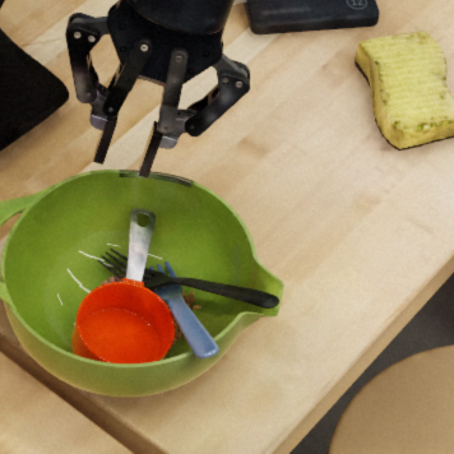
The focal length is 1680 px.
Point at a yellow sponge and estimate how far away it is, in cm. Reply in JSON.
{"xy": [395, 73], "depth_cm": 147.1}
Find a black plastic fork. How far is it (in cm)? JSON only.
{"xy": [163, 278], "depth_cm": 129.8}
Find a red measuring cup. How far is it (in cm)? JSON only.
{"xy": [106, 316], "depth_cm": 127.6}
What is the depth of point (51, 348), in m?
1.182
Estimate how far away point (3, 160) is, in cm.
140.6
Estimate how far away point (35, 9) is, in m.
1.521
